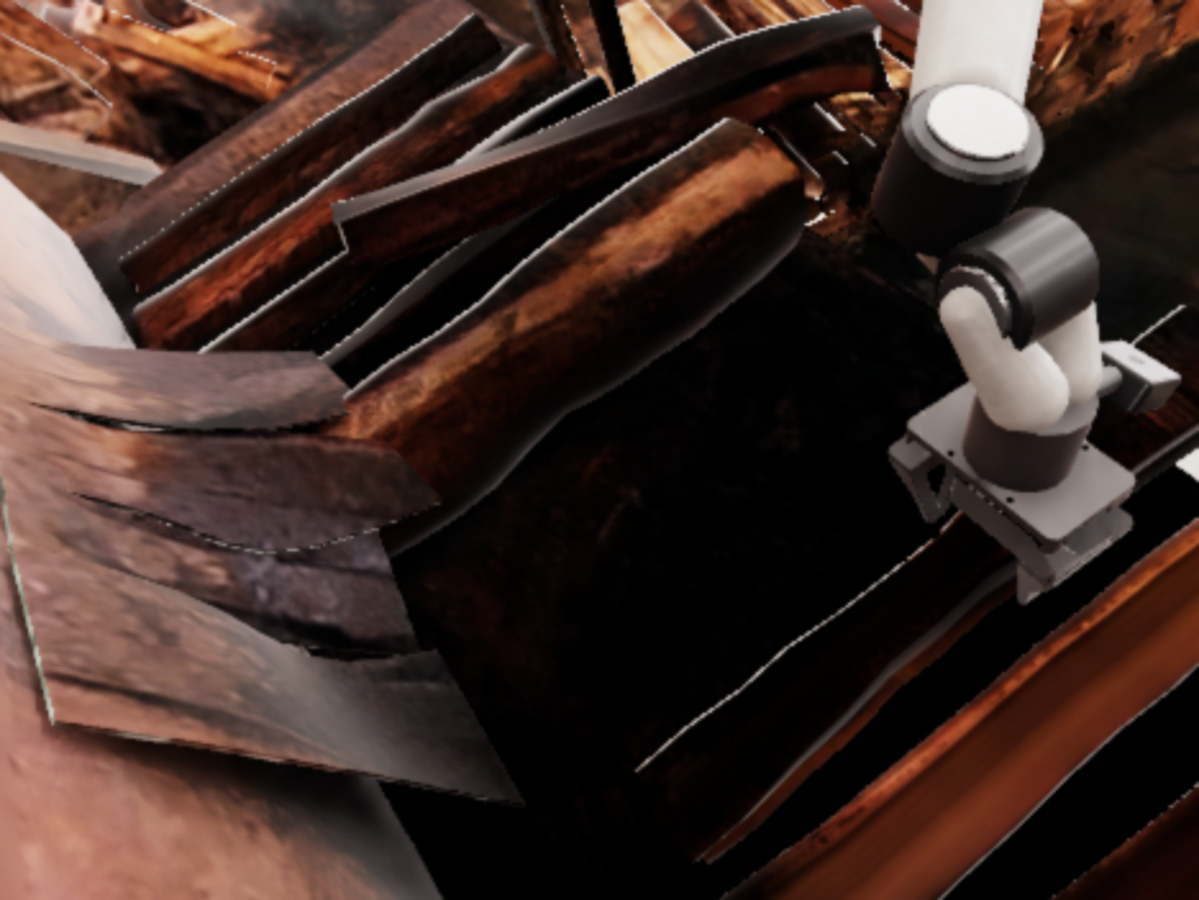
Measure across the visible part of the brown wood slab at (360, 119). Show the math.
True size: about 46.0 cm
Opposite edges: (128, 279), (490, 30)
Apparent size = sqrt((490 - 128)^2 + (279 - 30)^2) = 439 px
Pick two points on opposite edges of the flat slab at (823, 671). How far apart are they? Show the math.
True size: about 6.3 cm
Opposite edges: (797, 638), (865, 723)
Apparent size = sqrt((865 - 797)^2 + (723 - 638)^2) = 109 px
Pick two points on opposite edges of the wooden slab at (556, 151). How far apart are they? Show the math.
True size: about 49.0 cm
Opposite edges: (338, 227), (878, 41)
Apparent size = sqrt((878 - 338)^2 + (227 - 41)^2) = 571 px
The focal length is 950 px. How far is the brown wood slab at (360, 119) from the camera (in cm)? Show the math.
Distance from the camera = focal length * true size / apparent size = 950 * 46.0 / 439 = 99.5 cm
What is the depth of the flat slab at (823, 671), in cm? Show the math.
Distance from the camera = focal length * true size / apparent size = 950 * 6.3 / 109 = 54.9 cm
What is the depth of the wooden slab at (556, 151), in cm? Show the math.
Distance from the camera = focal length * true size / apparent size = 950 * 49.0 / 571 = 81.5 cm
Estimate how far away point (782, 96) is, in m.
0.812
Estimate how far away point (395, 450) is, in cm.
66.4
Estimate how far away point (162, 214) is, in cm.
104.7
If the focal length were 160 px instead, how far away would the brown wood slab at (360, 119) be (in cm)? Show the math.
Distance from the camera = focal length * true size / apparent size = 160 * 46.0 / 439 = 16.8 cm
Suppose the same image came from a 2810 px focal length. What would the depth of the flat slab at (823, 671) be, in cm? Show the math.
Distance from the camera = focal length * true size / apparent size = 2810 * 6.3 / 109 = 162.4 cm
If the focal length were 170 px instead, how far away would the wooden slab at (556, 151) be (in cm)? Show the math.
Distance from the camera = focal length * true size / apparent size = 170 * 49.0 / 571 = 14.6 cm
